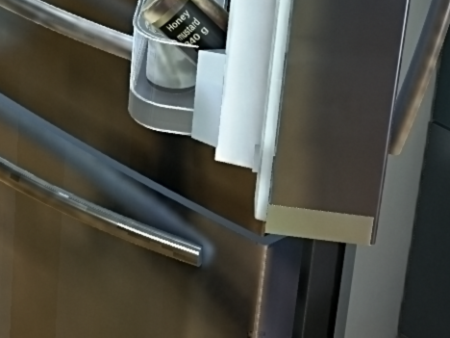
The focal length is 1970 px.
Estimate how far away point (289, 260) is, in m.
2.314
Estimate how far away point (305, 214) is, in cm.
177.3
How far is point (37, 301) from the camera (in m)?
2.615
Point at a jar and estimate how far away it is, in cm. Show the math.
Pixel: (182, 24)
Edge pixels: (174, 3), (222, 49)
Apparent size = sqrt((222 - 174)**2 + (49 - 3)**2) = 66 px
True size ~ 6.0 cm
Depth = focal length * true size / apparent size = 1970 * 6.0 / 66 = 179.1 cm
